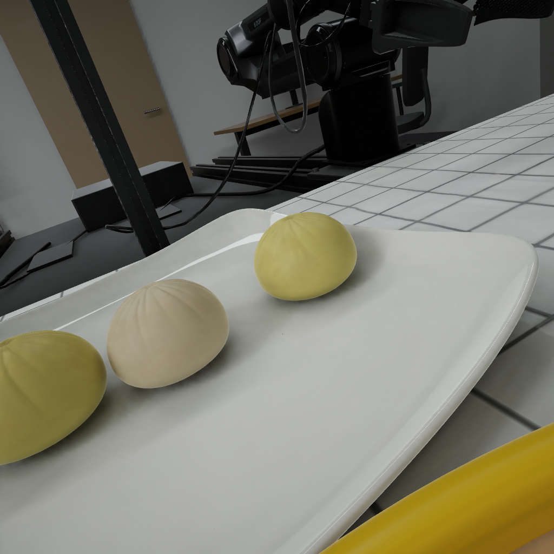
Input: Give the depth of the white steamed bun seen at (189,323) relative to the camera.
Output: The white steamed bun seen at (189,323) sits about 14.9 cm away.
Input: Looking at the picture, what's the actual width of the white steamed bun seen at (189,323)?
Output: My estimate is 4.8 cm.
